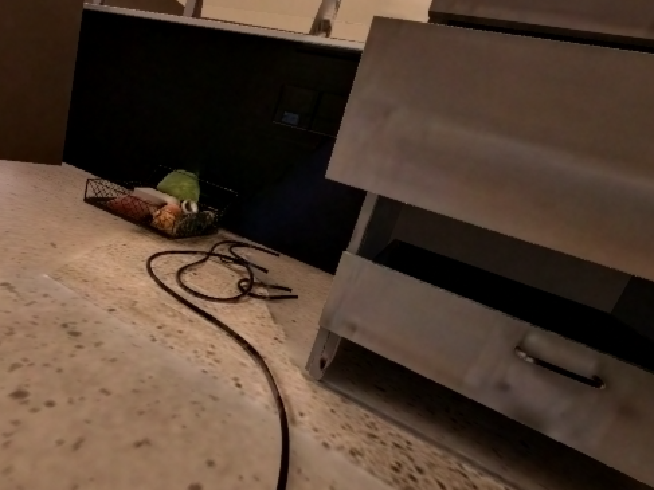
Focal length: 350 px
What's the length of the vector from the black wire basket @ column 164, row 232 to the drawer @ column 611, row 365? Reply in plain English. roughly 1116 millimeters
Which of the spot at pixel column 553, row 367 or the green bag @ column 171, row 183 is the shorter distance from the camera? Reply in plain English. The spot at pixel column 553, row 367 is the nearer one.
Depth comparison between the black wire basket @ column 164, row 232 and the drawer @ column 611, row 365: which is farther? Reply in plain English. The black wire basket is further.
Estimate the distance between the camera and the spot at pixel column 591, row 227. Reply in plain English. Its depth is about 277 millimeters.
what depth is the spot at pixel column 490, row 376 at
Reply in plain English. The depth is 537 millimeters.
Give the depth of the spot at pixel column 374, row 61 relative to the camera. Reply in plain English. The spot at pixel column 374, row 61 sits about 305 millimeters away.
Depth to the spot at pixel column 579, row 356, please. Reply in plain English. I'd say 504 millimeters.
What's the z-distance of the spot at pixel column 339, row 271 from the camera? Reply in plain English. Depth: 585 millimeters.
